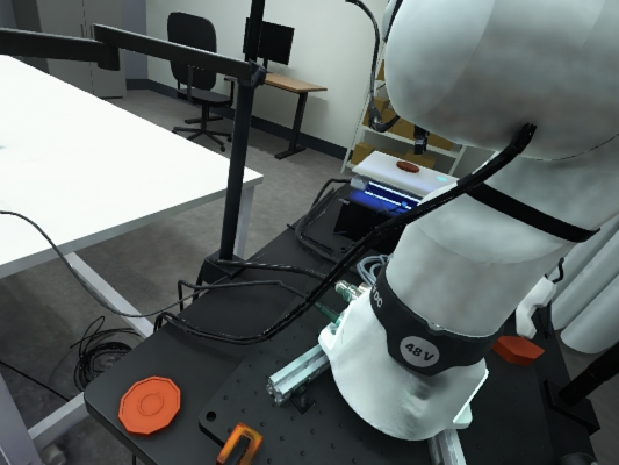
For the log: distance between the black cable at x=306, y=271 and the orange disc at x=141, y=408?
11.1 inches

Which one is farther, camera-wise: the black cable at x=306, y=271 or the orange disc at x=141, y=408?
the black cable

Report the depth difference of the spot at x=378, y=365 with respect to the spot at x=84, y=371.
-27.7 inches

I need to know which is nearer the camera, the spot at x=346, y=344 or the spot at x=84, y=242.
the spot at x=346, y=344

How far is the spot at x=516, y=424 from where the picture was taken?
16.8 inches

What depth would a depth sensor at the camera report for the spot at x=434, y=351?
10.9 inches

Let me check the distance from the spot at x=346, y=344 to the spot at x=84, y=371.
43.8 inches

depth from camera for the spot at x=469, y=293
9.8 inches

